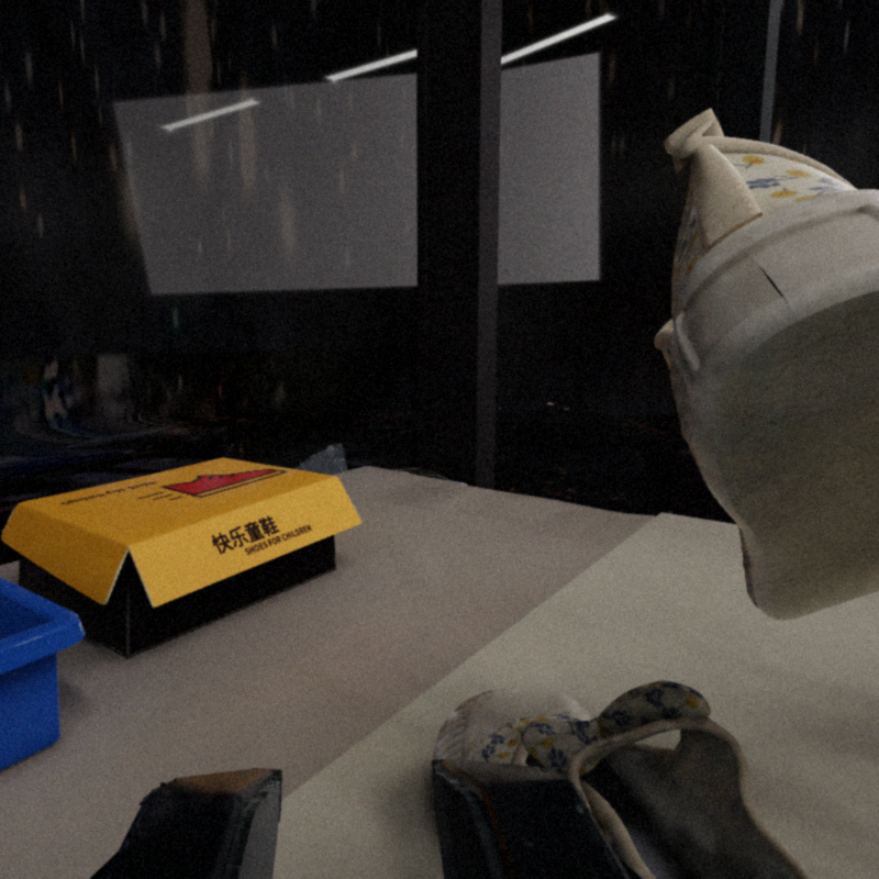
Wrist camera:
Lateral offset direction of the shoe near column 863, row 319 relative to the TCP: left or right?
Right, as far as I can tell.
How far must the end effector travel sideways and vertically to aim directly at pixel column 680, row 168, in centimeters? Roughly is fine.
Shift 8cm right and 10cm up.
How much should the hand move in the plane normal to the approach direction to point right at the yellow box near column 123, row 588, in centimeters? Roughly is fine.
Move the gripper 14cm left and 5cm down.
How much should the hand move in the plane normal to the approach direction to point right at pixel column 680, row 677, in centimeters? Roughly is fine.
Go 19cm right and 10cm down.
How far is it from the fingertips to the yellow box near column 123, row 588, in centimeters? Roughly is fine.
The yellow box near column 123, row 588 is 37cm away.
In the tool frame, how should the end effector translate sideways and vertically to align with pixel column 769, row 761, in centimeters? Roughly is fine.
The gripper should go 19cm right and 11cm down.
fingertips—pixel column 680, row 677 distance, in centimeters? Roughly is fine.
About 37cm from pixel column 680, row 677.
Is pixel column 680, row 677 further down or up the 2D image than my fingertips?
In the 2D image, pixel column 680, row 677 appears further up.
